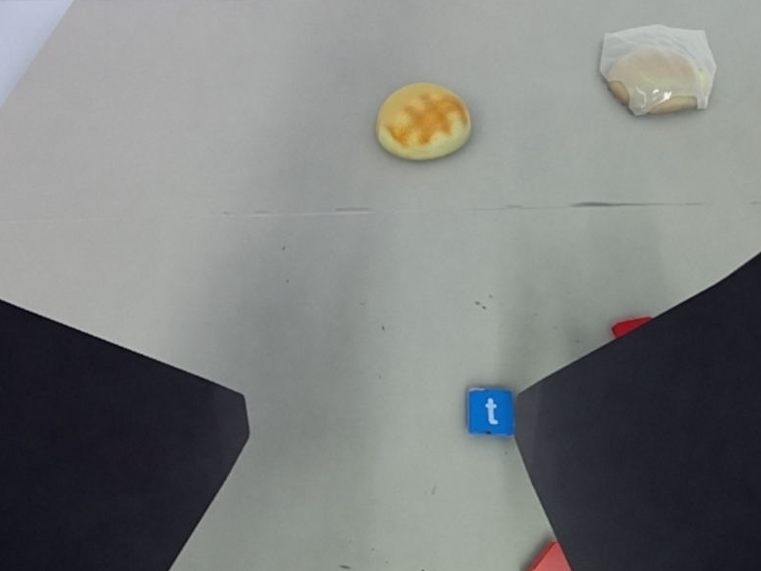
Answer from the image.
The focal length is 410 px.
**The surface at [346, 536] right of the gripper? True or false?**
False

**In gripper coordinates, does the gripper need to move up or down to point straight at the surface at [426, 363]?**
Shift down.

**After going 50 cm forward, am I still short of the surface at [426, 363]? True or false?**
False

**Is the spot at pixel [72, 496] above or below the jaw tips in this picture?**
In the picture, the spot at pixel [72, 496] is below the jaw tips.

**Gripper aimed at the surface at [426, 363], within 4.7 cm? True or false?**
False

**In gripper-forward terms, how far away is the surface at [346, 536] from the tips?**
Approx. 12.1 cm.

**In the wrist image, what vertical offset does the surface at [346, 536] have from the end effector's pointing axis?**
Approximately 18.3 cm down.

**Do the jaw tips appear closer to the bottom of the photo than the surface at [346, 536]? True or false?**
False.

